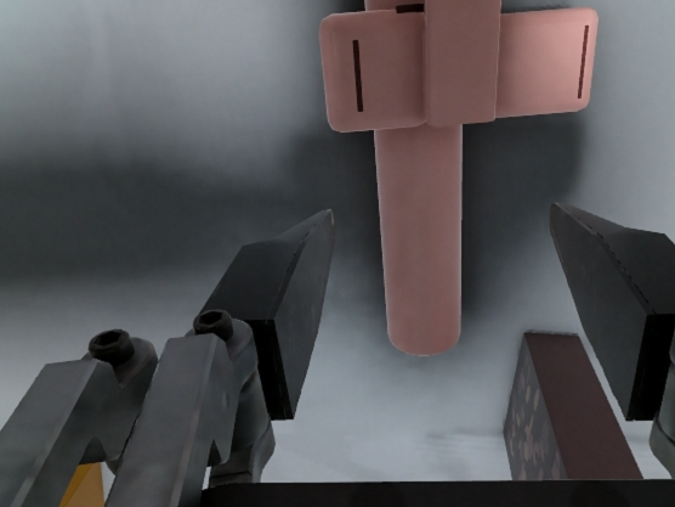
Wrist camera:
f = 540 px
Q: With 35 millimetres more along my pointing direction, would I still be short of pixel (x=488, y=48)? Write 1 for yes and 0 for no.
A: 0
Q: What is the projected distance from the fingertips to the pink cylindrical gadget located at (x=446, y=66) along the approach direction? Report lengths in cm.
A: 1.5
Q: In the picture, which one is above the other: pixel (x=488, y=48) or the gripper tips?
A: pixel (x=488, y=48)
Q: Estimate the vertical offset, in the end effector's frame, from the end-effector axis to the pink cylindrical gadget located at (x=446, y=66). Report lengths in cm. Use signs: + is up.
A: 3.4
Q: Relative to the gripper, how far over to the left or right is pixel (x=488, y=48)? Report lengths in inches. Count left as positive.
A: -0.4
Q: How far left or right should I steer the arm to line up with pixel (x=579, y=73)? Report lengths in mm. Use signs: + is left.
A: -35
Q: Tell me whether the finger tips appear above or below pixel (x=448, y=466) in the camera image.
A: above
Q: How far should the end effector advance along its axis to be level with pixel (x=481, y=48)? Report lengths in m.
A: 0.016
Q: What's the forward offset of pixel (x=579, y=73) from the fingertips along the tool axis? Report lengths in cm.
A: 2.4
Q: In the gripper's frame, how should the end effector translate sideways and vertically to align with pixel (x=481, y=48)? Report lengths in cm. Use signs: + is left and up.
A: -0.9, 3.8
